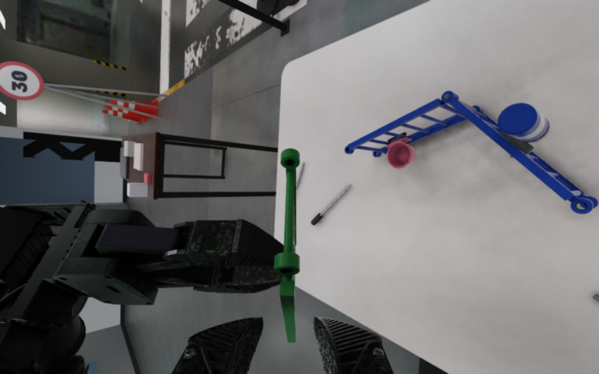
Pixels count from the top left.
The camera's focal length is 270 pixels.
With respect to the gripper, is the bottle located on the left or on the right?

right

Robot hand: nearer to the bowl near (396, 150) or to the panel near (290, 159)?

the panel

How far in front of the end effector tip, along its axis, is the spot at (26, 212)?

about 7.2 cm

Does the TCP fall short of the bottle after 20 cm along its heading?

nope

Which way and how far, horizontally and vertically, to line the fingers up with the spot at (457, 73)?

24.9 cm right, 23.0 cm up

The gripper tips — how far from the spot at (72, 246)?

about 17.2 cm

